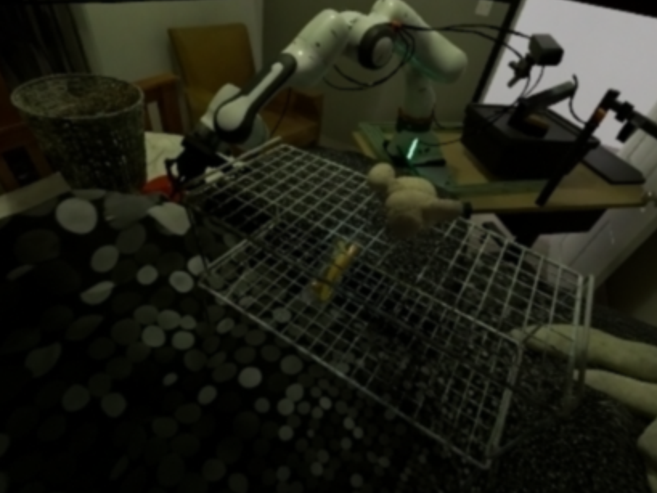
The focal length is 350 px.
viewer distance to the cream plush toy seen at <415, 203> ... 18.5 inches
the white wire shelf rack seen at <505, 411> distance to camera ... 19.9 inches
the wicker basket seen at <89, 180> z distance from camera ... 36.4 inches
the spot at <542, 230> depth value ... 62.2 inches
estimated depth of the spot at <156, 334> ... 28.3 inches
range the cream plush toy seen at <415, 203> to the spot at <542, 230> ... 55.4 inches
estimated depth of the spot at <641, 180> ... 60.1 inches
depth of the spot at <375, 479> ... 21.7 inches
